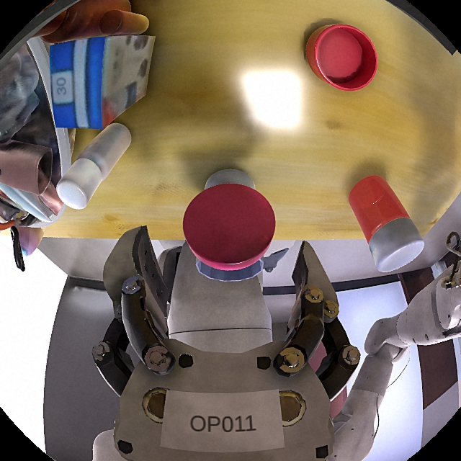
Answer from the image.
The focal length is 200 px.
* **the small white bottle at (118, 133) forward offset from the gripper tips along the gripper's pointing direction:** 5.8 cm
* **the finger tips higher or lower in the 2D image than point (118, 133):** Lower
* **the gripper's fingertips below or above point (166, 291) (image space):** Above
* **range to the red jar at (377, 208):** 16.4 cm
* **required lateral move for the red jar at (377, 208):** Right
